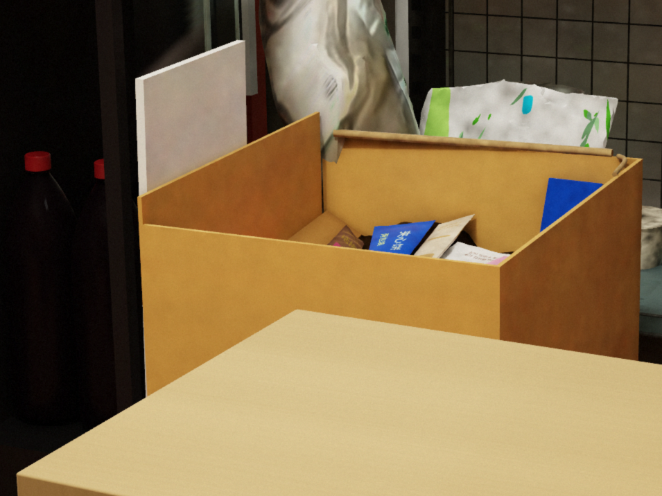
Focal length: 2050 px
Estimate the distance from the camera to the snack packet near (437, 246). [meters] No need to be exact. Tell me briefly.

The depth of the snack packet near (437, 246) is 2.4 m.

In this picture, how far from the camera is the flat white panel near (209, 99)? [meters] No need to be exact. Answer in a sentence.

The distance from the camera to the flat white panel near (209, 99) is 2.3 m.

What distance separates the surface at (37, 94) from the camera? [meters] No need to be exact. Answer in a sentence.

From where the picture was taken, the surface at (37, 94) is about 2.5 m away.

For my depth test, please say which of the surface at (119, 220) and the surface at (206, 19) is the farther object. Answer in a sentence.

Between the surface at (119, 220) and the surface at (206, 19), the more distant from the lens is the surface at (206, 19).

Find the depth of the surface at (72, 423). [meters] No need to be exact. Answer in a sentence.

From the look of it, the surface at (72, 423) is 2.4 m from the camera.

